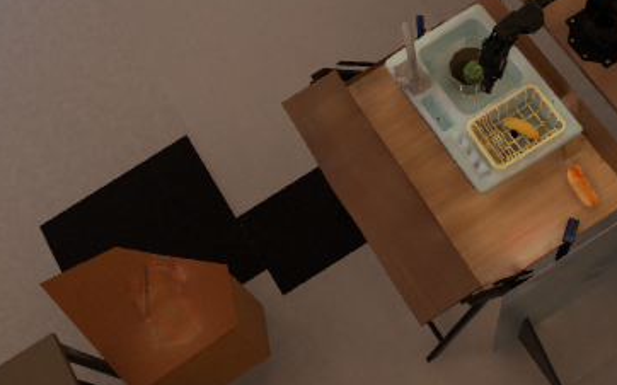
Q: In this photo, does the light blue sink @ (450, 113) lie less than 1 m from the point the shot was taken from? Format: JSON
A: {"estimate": false}
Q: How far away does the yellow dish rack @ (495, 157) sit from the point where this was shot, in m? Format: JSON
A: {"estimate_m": 2.03}
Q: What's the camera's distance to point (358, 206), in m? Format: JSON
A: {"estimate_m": 2.02}
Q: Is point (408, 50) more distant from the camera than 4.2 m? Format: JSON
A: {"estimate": false}
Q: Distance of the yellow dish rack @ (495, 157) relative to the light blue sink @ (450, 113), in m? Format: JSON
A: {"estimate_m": 0.14}
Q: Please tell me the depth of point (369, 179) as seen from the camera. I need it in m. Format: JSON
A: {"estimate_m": 2.03}
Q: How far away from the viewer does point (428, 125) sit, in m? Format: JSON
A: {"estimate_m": 2.10}
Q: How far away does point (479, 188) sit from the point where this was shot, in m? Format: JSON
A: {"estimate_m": 1.98}
